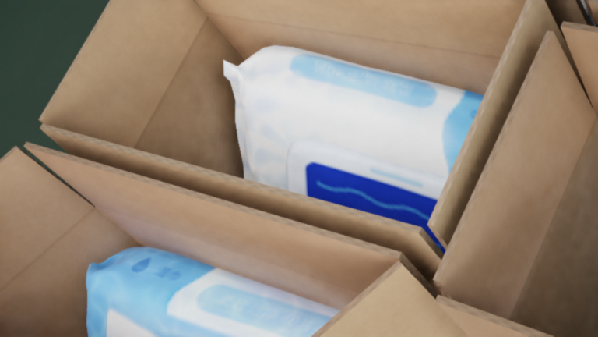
Depth estimate for point 65,79, please. In centimetres, please.
Answer:
It's about 41.2 cm away.
Now find how far point 65,79 is from point 289,24. In centimetres, please.
Answer:
I'd say 9.0 cm.
Give the 3D distance separating point 54,223 and point 577,195. In centimetres, please.
Answer:
I get 20.3 cm.
how far point 333,225 from point 218,161
In centimetres, please.
Answer:
The distance is about 16.2 cm.
Quick one: depth of point 218,161 (centimetres)?
Answer:
It's roughly 48.7 cm from the lens.
Relative to the camera, is point 333,225 farther off than point 289,24? Yes or no?
Answer:
no
